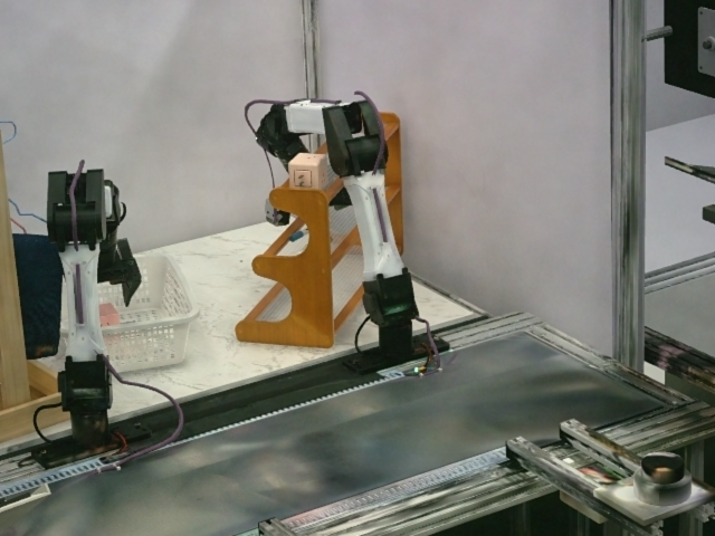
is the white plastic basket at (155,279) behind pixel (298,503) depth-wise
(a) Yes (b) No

a

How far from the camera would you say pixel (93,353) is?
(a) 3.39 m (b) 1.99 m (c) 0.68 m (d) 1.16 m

a

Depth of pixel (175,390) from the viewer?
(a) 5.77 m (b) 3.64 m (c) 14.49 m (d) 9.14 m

b

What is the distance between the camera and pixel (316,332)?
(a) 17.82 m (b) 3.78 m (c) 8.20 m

b

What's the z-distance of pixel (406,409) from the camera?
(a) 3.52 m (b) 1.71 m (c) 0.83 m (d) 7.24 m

a

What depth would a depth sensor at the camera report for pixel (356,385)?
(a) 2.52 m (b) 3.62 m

b

